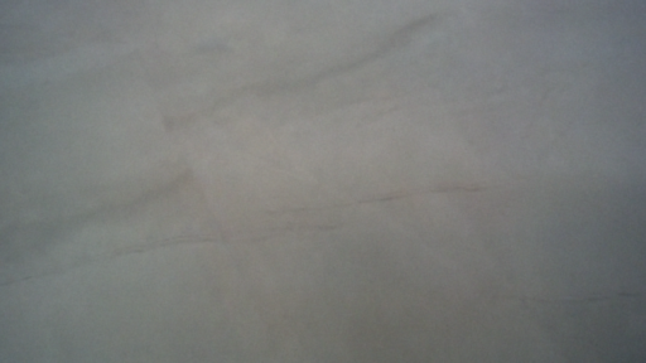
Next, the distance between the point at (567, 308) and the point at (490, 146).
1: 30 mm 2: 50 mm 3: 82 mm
2
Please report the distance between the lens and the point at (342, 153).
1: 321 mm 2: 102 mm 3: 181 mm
3
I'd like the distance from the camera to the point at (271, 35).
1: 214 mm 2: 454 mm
1
